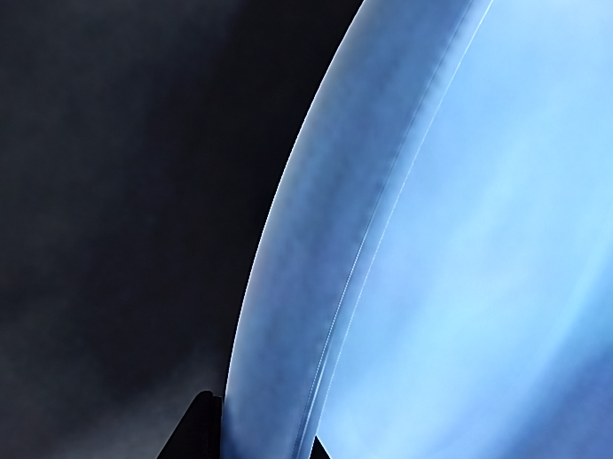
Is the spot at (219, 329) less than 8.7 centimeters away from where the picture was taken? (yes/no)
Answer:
No
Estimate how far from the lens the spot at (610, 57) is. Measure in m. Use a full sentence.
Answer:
The camera is separated from the spot at (610, 57) by 0.163 meters.
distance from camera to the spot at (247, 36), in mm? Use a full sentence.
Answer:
Seen from the camera, the spot at (247, 36) lies at a depth of 109 millimeters.
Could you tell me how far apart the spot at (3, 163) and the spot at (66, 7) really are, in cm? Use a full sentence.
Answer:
The segment joining the spot at (3, 163) and the spot at (66, 7) has a length of 2.1 centimeters.
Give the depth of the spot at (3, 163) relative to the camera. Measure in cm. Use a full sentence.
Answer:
The spot at (3, 163) lies at roughly 9.2 centimeters from the camera.
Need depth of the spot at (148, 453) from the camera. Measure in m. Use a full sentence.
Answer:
Seen from the camera, the spot at (148, 453) lies at a depth of 0.133 meters.
